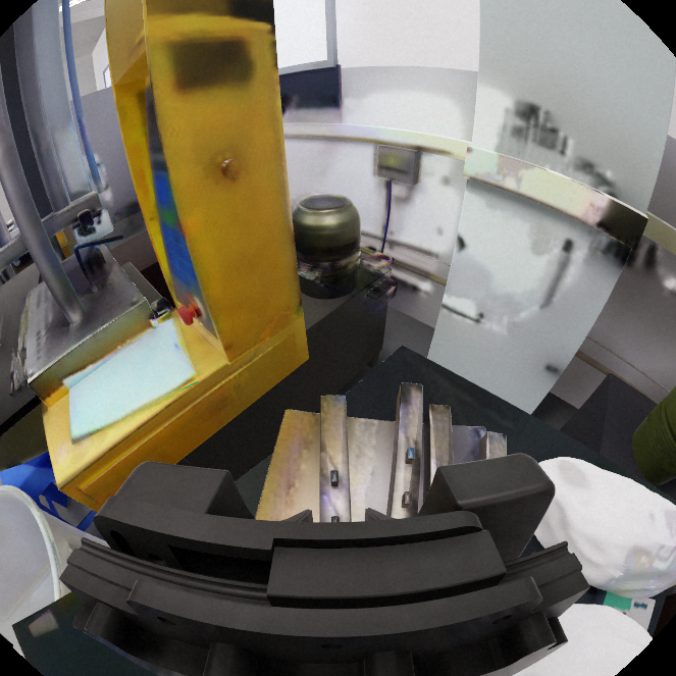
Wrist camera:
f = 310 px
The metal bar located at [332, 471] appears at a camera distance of 16.5 centimetres.
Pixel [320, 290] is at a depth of 101.2 centimetres.
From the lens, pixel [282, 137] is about 32.5 centimetres away.
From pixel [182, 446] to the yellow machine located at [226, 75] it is 52.9 centimetres.
